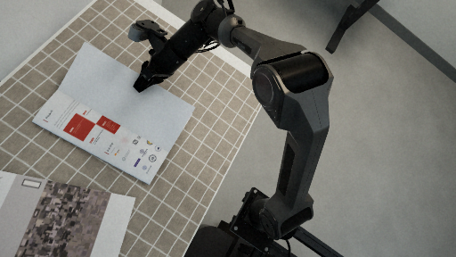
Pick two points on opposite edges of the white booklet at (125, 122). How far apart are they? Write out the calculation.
Physical size ≈ 29.0 cm
Endpoints: (61, 83), (170, 149)
Size in the image = √((170 - 61)² + (149 - 83)²) = 127 px
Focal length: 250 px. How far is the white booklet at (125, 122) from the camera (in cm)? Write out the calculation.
Distance = focal length × physical size / size in the image = 250 × 29.0 / 127 = 57.1 cm
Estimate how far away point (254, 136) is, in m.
1.559
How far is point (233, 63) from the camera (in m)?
0.765
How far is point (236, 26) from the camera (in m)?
0.427
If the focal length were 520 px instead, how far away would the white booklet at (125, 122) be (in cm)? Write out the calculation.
Distance = focal length × physical size / size in the image = 520 × 29.0 / 127 = 118.7 cm
